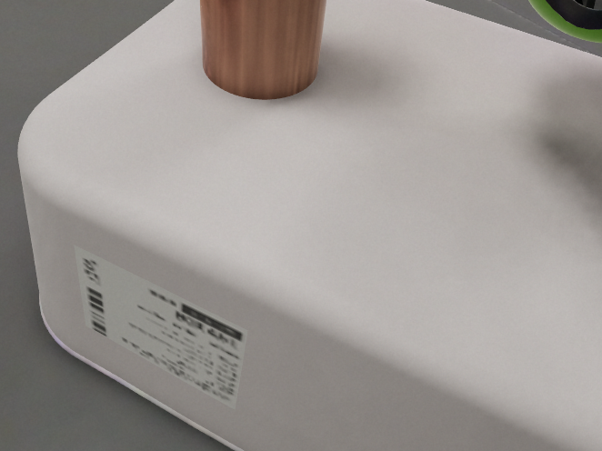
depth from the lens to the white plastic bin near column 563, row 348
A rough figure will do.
~17 centimeters

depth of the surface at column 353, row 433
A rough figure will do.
~19 centimeters

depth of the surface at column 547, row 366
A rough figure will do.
~16 centimeters

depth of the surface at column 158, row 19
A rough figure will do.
~25 centimeters

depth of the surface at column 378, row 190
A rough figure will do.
~20 centimeters

